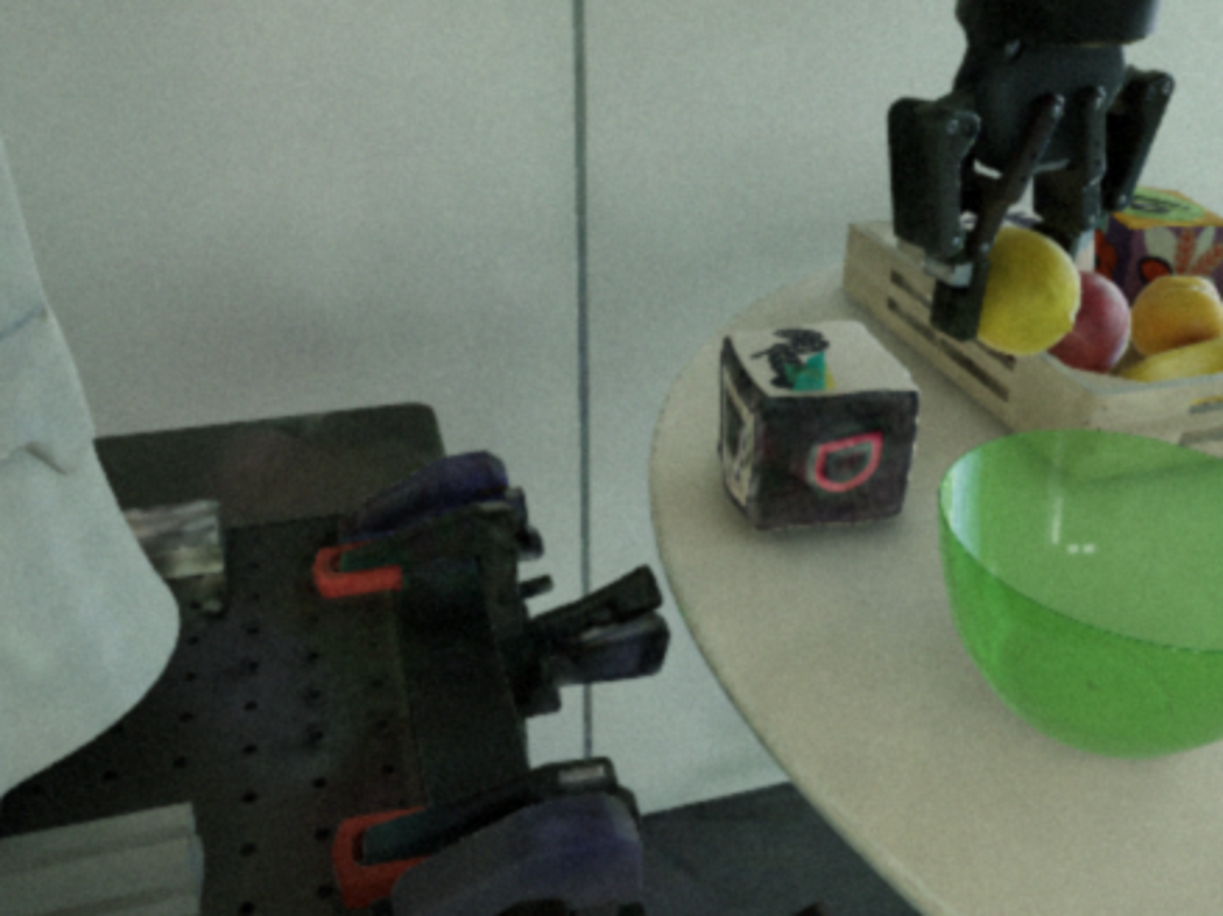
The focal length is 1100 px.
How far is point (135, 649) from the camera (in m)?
0.398
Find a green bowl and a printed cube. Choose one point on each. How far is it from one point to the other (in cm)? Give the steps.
Green bowl: pixel (1190, 599), depth ≈ 48.3 cm
Printed cube: pixel (855, 431), depth ≈ 54.1 cm
Difference across the image ≈ 15.5 cm
Depth difference = 54.1 − 48.3 = 5.8 cm
Straight-line distance = √(difference across the image² + depth difference²) = √(15.5² + 5.8²) = 16.5 cm
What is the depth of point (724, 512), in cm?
58.3
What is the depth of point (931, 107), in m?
0.413
